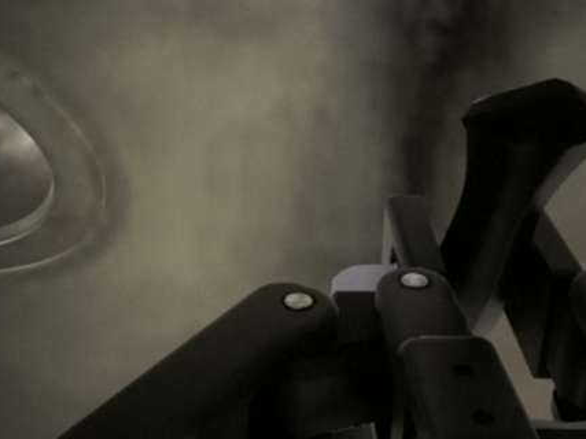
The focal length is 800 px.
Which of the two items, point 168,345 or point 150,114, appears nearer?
point 150,114

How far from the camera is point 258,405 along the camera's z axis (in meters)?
0.123

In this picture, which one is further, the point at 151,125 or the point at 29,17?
the point at 151,125

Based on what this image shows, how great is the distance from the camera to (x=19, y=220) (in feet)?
0.735

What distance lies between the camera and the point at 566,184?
0.184 meters

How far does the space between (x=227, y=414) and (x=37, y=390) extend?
0.237 metres

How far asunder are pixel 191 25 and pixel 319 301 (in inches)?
2.38

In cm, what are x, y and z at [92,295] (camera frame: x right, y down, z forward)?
(-6.1, 2.3, 24.6)

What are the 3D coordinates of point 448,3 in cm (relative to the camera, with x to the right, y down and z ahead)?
(2.7, -3.8, 13.9)

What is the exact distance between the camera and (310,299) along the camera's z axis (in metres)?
0.118

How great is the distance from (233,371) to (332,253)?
11.6 cm

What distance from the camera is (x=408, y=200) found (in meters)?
0.160

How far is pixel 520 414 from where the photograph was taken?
87mm

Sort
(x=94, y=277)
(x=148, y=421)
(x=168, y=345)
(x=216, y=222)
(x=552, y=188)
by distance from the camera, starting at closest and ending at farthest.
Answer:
(x=148, y=421), (x=552, y=188), (x=216, y=222), (x=94, y=277), (x=168, y=345)

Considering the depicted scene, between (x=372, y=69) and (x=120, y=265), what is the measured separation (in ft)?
0.353

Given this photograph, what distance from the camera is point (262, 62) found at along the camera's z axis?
0.155 metres

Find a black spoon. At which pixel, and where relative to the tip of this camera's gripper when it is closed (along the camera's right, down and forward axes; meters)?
(524, 152), offset (-0.002, -0.013, -0.057)

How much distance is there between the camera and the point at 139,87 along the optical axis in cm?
16.4
